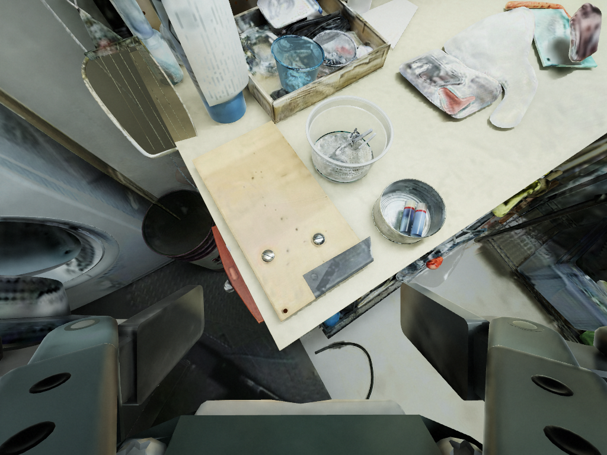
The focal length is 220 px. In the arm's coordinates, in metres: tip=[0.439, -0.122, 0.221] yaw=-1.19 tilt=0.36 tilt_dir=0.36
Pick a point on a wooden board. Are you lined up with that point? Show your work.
Wooden board: pixel (290, 205)
Going straight down, the gripper lands at: (302, 299)
Offset right in the picture ≈ -0.017 m
Offset up in the picture ≈ 0.122 m
Picture right, in the arm's axes = (cos(yaw), sin(yaw)) = (cos(-1.19), sin(-1.19)) = (0.372, -0.928)
Picture up, in the arm's axes = (-sin(yaw), cos(yaw)) = (0.928, 0.372)
Move = offset right * picture right + offset up * picture up = -0.017 * (0.372, -0.928) + 0.122 * (0.928, 0.372) = (0.107, 0.061) m
Target = tip + move = (0.439, -0.122) + (0.107, 0.061) = (0.546, -0.061) m
Length of the move = sqrt(0.107^2 + 0.061^2) = 0.123 m
Lined up (within 0.02 m)? 0.123 >= 0.02, so no
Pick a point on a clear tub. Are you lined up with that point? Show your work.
Clear tub: pixel (348, 133)
Going straight down, the gripper lands at: (302, 299)
Offset right in the picture ≈ 0.076 m
Offset up in the picture ≈ 0.258 m
Picture right, in the arm's axes = (cos(yaw), sin(yaw)) = (cos(-1.19), sin(-1.19)) = (0.372, -0.928)
Picture up, in the arm's axes = (-sin(yaw), cos(yaw)) = (0.928, 0.372)
Move = offset right * picture right + offset up * picture up = 0.076 * (0.372, -0.928) + 0.258 * (0.928, 0.372) = (0.268, 0.025) m
Target = tip + move = (0.439, -0.122) + (0.268, 0.025) = (0.707, -0.097) m
Length of the move = sqrt(0.268^2 + 0.025^2) = 0.269 m
Lined up (within 0.02 m)? 0.269 >= 0.02, so no
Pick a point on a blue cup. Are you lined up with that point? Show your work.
Blue cup: pixel (302, 63)
Going straight down, the gripper lands at: (302, 299)
Offset right in the picture ≈ 0.002 m
Offset up in the picture ≈ 0.386 m
Picture right, in the arm's axes = (cos(yaw), sin(yaw)) = (cos(-1.19), sin(-1.19)) = (0.372, -0.928)
Picture up, in the arm's axes = (-sin(yaw), cos(yaw)) = (0.928, 0.372)
Move = offset right * picture right + offset up * picture up = 0.002 * (0.372, -0.928) + 0.386 * (0.928, 0.372) = (0.359, 0.142) m
Target = tip + move = (0.439, -0.122) + (0.359, 0.142) = (0.798, 0.020) m
Length of the move = sqrt(0.359^2 + 0.142^2) = 0.386 m
Lined up (within 0.02 m)? 0.386 >= 0.02, so no
